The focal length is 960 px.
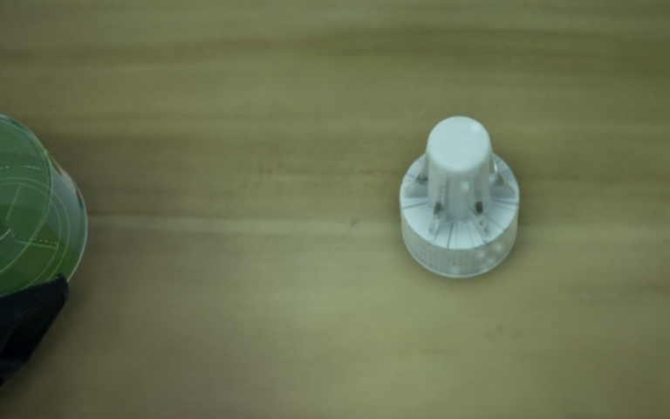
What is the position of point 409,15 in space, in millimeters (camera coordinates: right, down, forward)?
(21, -54, 270)

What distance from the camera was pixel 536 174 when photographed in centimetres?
24.5

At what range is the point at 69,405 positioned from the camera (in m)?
0.23

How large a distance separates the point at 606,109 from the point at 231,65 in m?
0.10

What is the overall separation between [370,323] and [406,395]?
0.02 m

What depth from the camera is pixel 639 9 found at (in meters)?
0.26

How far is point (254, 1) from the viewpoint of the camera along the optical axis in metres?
0.28

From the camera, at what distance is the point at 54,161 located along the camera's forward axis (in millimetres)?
226

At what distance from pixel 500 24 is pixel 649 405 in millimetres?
110

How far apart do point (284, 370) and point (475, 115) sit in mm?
83

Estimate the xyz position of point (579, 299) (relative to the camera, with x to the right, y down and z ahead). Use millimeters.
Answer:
(58, 21, 229)

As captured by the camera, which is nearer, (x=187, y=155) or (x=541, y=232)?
(x=541, y=232)

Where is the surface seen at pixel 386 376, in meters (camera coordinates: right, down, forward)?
(0.012, 0.039, 0.227)

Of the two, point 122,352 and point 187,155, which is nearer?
point 122,352

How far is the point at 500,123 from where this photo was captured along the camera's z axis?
9.93 inches

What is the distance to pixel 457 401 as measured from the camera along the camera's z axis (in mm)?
222

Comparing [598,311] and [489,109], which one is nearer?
[598,311]

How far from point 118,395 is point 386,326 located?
2.62 inches

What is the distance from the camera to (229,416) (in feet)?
0.74

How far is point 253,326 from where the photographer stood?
9.30 inches

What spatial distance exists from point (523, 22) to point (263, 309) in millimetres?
106
